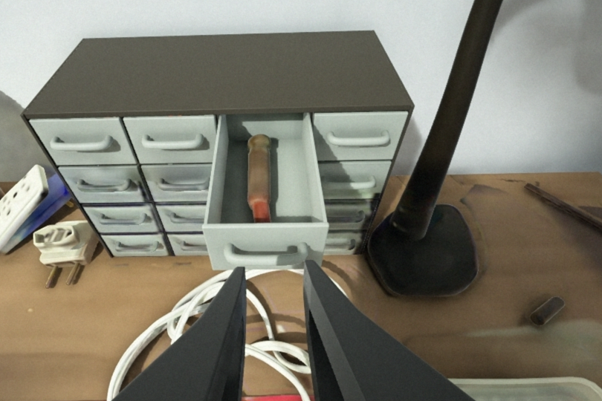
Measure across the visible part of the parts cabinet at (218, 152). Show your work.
Actual span ≈ 22.0 cm
Opposite edges: (46, 157), (399, 147)
Span in the image = √((399 - 46)² + (157 - 147)²) = 353 px
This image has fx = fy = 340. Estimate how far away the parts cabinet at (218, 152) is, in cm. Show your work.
Depth = focal length · actual span / span in the image = 340 · 22.0 / 353 = 21.2 cm
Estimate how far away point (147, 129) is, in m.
0.199
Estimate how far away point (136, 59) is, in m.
0.235
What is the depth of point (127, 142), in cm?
20.7
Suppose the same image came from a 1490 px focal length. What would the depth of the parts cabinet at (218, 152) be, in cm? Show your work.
Depth = focal length · actual span / span in the image = 1490 · 22.0 / 353 = 92.9 cm
